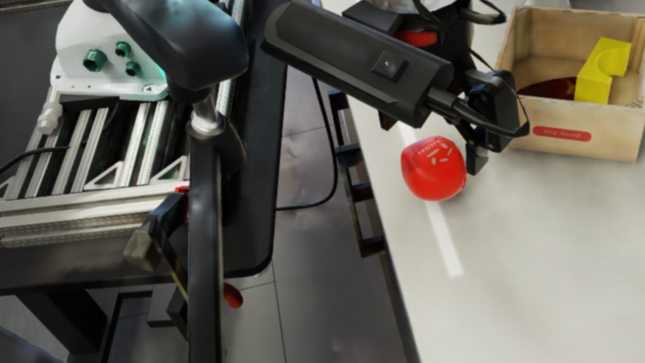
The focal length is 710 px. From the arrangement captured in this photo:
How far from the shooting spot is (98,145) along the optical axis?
84.5cm

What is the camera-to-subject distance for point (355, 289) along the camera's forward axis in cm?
159.3

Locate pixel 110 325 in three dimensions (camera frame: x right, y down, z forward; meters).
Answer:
(-0.444, 0.303, 1.513)

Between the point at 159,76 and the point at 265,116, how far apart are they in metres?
0.14

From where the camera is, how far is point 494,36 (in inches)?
29.93

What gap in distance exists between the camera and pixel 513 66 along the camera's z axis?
2.356 ft

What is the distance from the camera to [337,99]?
35.17 inches

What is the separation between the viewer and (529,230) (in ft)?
1.95

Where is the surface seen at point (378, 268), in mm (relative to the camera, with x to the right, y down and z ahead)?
(127, 199, 1618)

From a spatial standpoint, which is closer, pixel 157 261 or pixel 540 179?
pixel 540 179

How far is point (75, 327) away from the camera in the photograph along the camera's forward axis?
1.39 metres

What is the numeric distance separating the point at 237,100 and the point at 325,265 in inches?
32.62

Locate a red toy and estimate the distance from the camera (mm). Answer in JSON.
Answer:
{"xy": [440, 175], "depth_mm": 591}

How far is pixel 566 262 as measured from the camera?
1.863 feet

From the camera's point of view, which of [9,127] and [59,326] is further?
[59,326]

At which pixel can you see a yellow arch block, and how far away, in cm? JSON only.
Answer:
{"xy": [593, 81], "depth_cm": 62.4}

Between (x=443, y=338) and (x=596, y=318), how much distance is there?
117 mm

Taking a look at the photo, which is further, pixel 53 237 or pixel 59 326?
pixel 59 326

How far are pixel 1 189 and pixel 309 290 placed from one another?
885 mm
